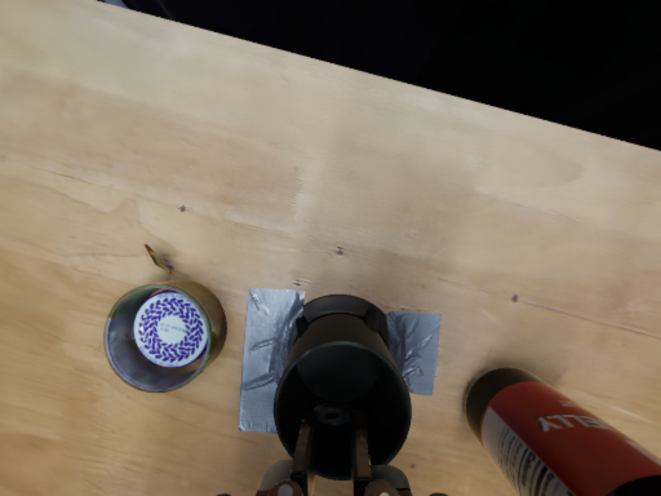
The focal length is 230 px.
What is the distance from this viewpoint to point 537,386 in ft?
0.537

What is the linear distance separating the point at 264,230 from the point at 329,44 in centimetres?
47.1

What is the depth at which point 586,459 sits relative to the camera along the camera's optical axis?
115 millimetres

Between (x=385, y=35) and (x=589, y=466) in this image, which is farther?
(x=385, y=35)

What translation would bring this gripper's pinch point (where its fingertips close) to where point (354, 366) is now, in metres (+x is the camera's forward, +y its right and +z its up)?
(0.073, 0.019, -0.006)

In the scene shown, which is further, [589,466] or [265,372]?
[265,372]

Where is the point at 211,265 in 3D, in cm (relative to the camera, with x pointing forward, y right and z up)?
(19.7, -10.2, -1.5)

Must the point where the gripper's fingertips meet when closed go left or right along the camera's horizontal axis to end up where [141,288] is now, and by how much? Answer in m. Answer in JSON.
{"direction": "left", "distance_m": 0.143}

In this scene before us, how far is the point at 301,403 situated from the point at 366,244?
132 millimetres

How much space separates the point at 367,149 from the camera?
0.631 ft

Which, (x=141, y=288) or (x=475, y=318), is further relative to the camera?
(x=475, y=318)

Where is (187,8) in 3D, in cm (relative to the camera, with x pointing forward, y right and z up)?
(49.2, -30.5, 51.3)

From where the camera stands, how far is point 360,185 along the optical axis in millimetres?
193

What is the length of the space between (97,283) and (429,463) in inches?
12.87

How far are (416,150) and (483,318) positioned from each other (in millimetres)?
153

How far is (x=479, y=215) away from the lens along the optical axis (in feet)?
0.633

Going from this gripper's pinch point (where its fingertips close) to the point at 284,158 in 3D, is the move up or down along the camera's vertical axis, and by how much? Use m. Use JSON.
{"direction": "up", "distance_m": 0.170}

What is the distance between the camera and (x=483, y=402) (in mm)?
175

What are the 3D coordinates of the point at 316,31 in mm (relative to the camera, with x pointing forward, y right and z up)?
(449, -26, 422)

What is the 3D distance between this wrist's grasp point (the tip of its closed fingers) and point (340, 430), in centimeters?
5.7

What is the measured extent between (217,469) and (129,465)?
7.8cm

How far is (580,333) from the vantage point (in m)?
0.195

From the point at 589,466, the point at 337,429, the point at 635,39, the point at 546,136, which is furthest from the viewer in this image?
the point at 635,39

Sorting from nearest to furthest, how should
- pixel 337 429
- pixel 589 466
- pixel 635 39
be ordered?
pixel 589 466 < pixel 337 429 < pixel 635 39

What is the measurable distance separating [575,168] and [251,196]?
0.890 feet

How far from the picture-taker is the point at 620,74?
37.7 centimetres

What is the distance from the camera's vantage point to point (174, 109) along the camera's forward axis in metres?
0.193
